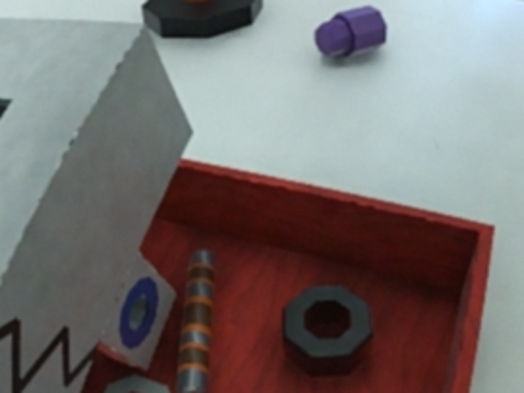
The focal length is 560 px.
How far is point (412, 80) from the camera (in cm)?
26.9
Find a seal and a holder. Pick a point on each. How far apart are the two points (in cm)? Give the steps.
Seal: at (347, 302), depth ≈ 15.2 cm
Holder: at (213, 6), depth ≈ 29.6 cm
Difference across the image ≈ 17.1 cm
Depth difference = 29.6 - 15.2 = 14.4 cm
Distance = √(difference across the image² + depth difference²) = √(17.1² + 14.4²) = 22.4 cm
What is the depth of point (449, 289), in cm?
17.0
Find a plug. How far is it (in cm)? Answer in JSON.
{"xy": [341, 31], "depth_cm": 26.7}
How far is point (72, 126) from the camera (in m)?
0.10
